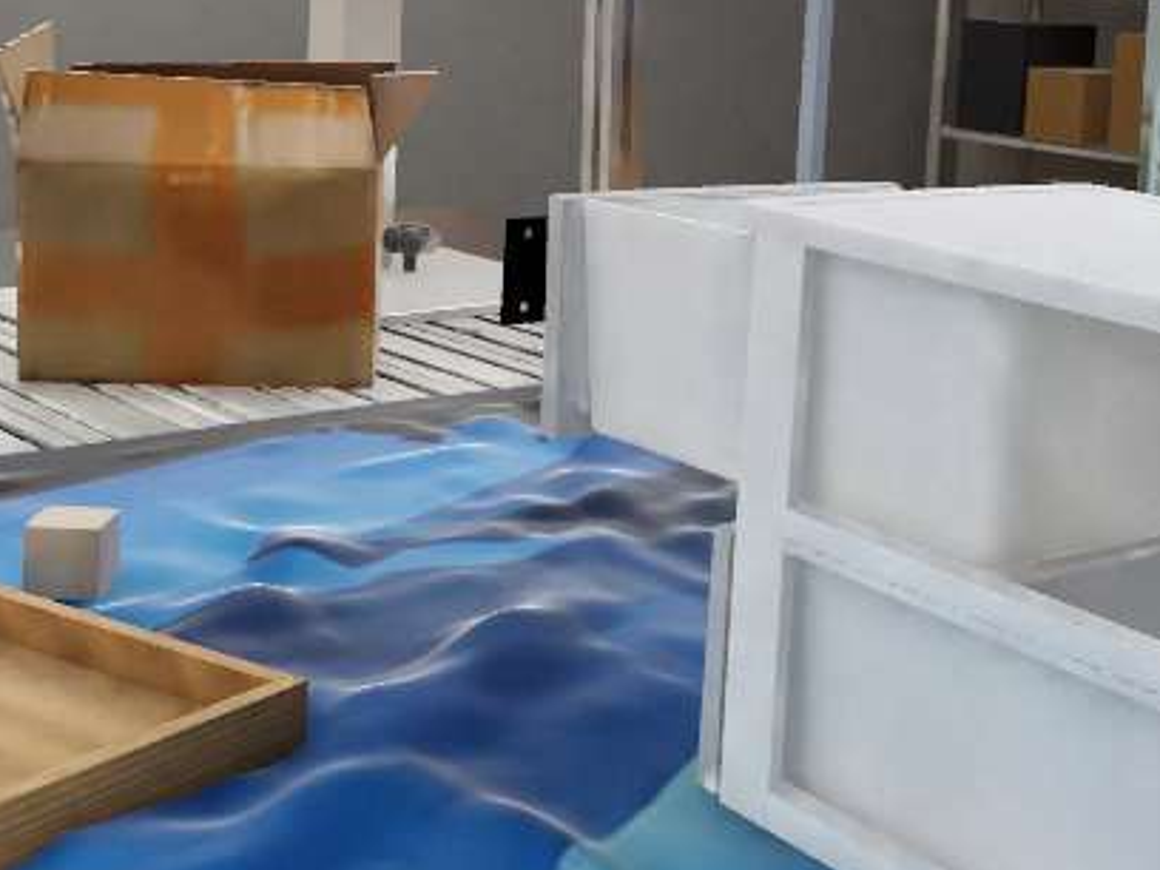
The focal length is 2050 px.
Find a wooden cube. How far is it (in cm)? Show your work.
Location: (89, 544)
Opposite edges: (23, 552), (119, 552)
Span in the image = 119 - 23 = 96 px
True span: about 3.8 cm
Distance = focal length * true span / span in the image = 2050 * 3.8 / 96 = 81.1 cm
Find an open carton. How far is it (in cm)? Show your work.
Location: (280, 237)
Opposite edges: (14, 199), (380, 239)
Span in the image = sqrt((380 - 14)^2 + (239 - 199)^2) = 368 px
True span: about 20.8 cm
Distance = focal length * true span / span in the image = 2050 * 20.8 / 368 = 115.9 cm
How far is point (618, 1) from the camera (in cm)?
135.3
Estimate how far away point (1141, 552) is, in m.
0.653
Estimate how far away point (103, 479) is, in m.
1.011
